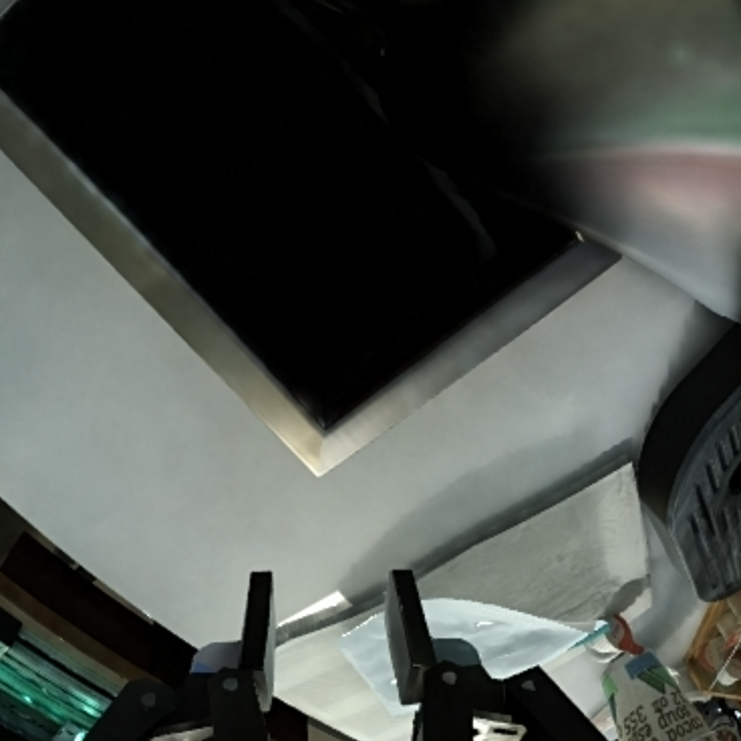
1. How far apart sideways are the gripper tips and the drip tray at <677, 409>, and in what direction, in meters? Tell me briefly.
0.193 m right.
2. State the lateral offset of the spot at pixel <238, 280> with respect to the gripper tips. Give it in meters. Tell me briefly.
It comes to 0.075 m left.
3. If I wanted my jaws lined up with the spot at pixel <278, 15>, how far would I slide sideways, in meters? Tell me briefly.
That's 0.029 m left.
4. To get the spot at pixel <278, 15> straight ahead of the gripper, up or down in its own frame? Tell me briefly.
Go up.
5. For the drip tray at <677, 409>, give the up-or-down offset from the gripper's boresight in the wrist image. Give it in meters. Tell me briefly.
Looks like 0.030 m up.
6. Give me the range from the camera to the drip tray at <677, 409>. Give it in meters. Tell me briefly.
0.204 m or so.
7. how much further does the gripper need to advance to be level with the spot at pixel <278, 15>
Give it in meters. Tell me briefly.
Estimated 0.315 m.
